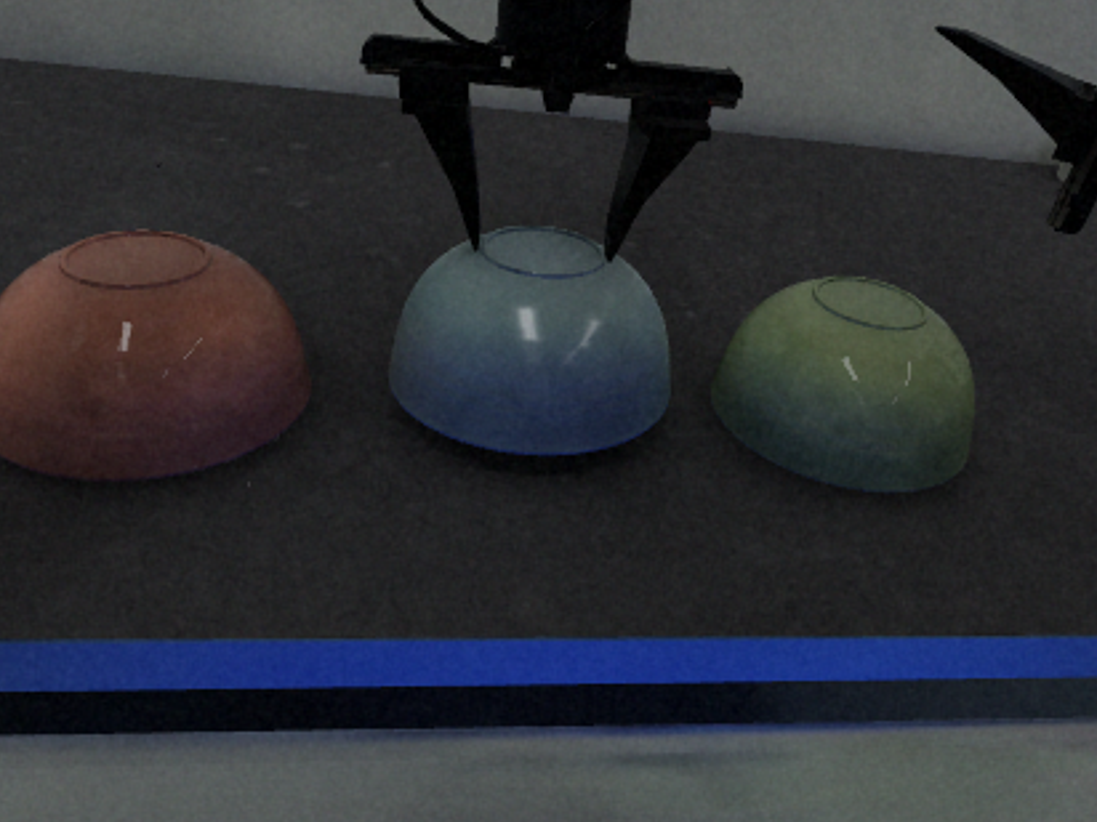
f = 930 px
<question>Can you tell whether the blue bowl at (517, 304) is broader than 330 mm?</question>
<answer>no</answer>
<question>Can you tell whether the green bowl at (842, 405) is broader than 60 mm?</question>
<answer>yes</answer>
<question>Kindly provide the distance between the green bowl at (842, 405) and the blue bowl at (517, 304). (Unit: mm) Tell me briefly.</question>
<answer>They're about 167 mm apart.</answer>
